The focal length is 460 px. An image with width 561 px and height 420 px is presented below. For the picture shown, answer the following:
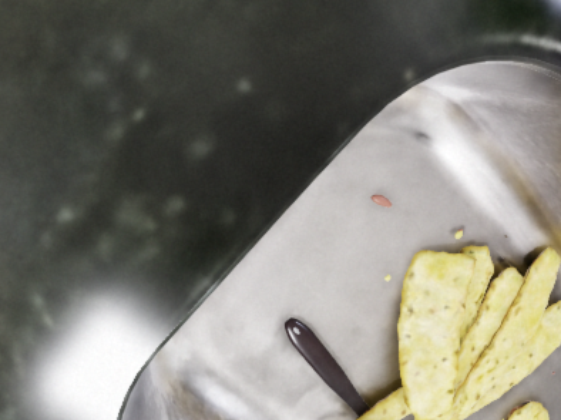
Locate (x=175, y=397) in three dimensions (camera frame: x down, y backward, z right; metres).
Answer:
(0.140, -0.317, -0.080)

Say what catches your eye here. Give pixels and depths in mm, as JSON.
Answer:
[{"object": "dark spatula", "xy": [294, 326], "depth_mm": 348}, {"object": "yellow speckled peel", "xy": [430, 386], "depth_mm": 358}]

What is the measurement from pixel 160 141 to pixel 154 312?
6.1 centimetres

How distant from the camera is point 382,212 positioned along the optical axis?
1.149 ft

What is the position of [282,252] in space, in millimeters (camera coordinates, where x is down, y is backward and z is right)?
(32, -344, 2)

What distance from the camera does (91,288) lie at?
0.155 meters

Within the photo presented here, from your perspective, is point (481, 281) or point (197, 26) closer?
point (197, 26)

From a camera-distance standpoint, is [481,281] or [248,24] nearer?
[248,24]

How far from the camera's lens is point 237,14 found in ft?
0.481

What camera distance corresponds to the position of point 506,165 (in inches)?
12.88

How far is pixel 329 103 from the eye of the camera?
15.6 centimetres

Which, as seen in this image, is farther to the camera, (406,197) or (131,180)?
(406,197)

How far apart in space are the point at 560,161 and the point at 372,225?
0.151m

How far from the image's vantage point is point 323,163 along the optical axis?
0.159 meters

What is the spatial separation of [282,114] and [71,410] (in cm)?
14.3

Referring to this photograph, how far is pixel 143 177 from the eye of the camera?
0.151 m

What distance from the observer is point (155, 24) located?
0.143 meters

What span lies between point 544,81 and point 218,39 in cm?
15.9
